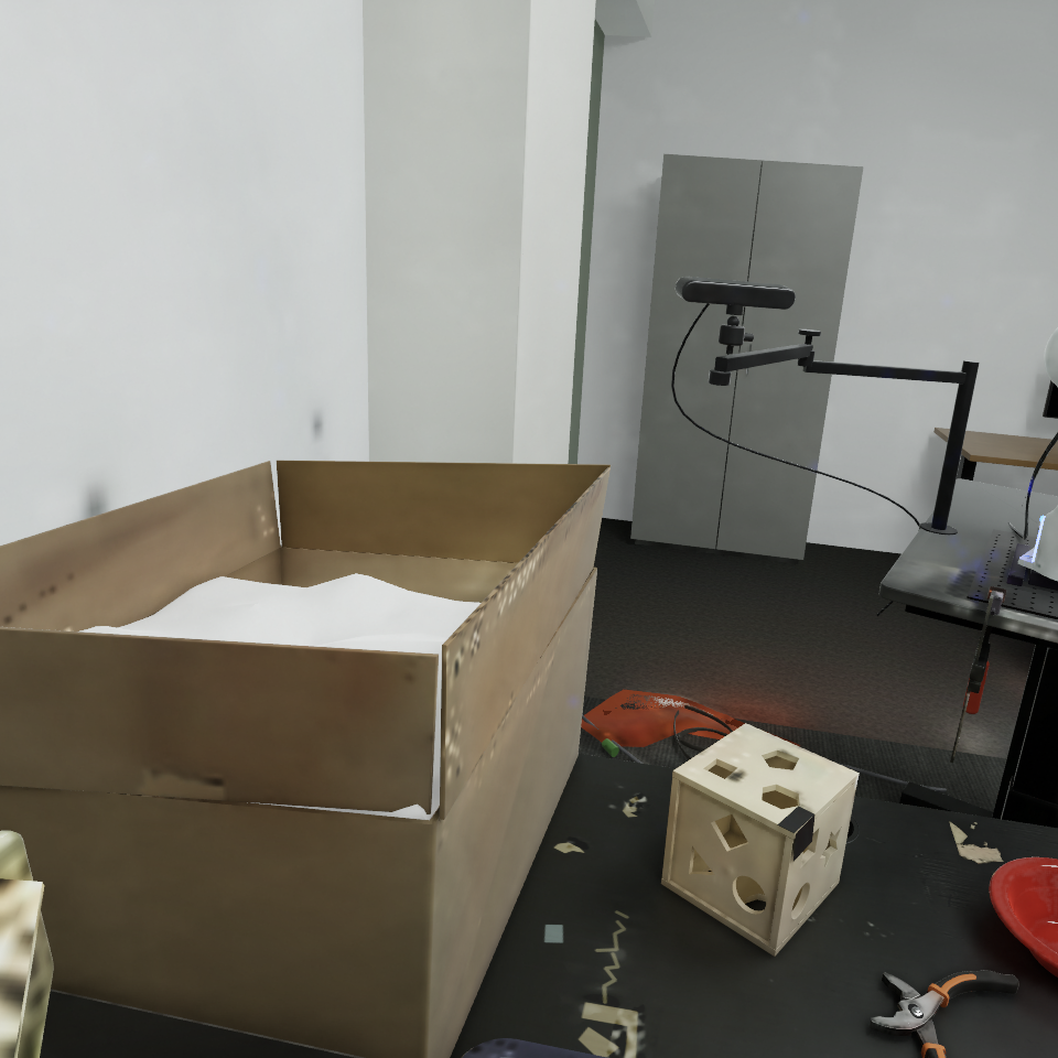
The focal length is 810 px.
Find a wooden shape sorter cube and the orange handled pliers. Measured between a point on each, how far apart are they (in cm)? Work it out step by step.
Wooden shape sorter cube: at (747, 795), depth ~ 79.0 cm
Orange handled pliers: at (909, 1013), depth ~ 71.7 cm
Offset across the image ~ 21.5 cm
Depth offset = 79.0 - 71.7 = 7.3 cm
Distance = sqrt(offset across the image**2 + depth offset**2) = sqrt(21.5**2 + 7.3**2) = 22.7 cm
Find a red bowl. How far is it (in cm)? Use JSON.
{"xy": [1038, 902], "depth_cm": 85.8}
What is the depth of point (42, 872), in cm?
57.3
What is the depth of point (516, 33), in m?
1.613
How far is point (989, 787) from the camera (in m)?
2.383
